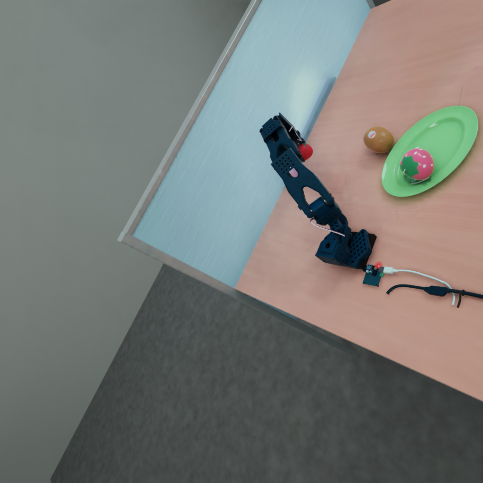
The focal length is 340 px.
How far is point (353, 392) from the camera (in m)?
1.352
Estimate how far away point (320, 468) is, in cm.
131.2
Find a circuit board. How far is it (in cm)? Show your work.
Pixel: (373, 270)
Endpoints: (377, 286), (382, 262)
Apparent size = √((382 - 377)² + (286 - 262)²) = 25 px
Physical size ≈ 5.0 cm
Depth = focal length × physical size / apparent size = 340 × 5.0 / 25 = 68.0 cm
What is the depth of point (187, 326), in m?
2.312
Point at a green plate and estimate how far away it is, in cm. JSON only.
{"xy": [455, 136], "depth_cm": 69.8}
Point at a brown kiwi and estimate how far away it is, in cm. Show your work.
Pixel: (382, 142)
Endpoints: (365, 132), (392, 146)
Apparent size = √((392 - 365)² + (146 - 132)²) = 30 px
Physical size ≈ 7.2 cm
Depth = focal length × physical size / apparent size = 340 × 7.2 / 30 = 81.6 cm
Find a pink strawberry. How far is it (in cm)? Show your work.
Pixel: (417, 168)
Endpoints: (412, 149), (422, 183)
Apparent size = √((422 - 412)² + (183 - 149)²) = 35 px
Physical size ≈ 7.4 cm
Depth = focal length × physical size / apparent size = 340 × 7.4 / 35 = 71.9 cm
